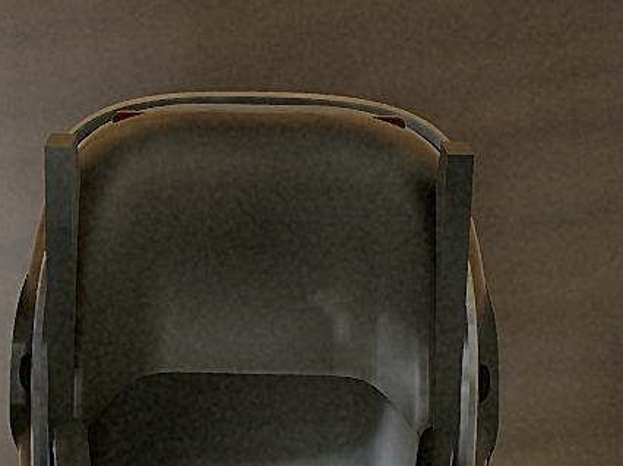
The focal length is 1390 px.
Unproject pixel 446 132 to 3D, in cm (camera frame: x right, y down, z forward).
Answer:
(1.3, -1.0, 13.5)

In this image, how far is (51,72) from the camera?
0.132m

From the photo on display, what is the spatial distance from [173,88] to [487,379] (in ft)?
0.205

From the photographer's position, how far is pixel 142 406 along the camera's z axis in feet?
0.254

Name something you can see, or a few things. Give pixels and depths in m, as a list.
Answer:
- dark silver toy car [193, 453]: 0.077 m

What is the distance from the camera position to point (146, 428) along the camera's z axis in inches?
3.03

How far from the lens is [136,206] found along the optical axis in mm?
77

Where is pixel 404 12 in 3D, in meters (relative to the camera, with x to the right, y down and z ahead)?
(0.009, -0.021, 0.133)

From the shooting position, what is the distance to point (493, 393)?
8.0 centimetres

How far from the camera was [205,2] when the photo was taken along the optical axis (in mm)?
132

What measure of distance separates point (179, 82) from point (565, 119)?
0.123 feet

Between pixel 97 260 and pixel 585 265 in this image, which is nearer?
pixel 97 260

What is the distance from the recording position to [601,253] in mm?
138

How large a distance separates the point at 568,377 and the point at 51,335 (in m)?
0.076

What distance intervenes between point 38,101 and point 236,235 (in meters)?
0.062

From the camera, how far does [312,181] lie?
7.7 centimetres

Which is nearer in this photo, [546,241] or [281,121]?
[281,121]

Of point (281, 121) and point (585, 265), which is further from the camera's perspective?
point (585, 265)
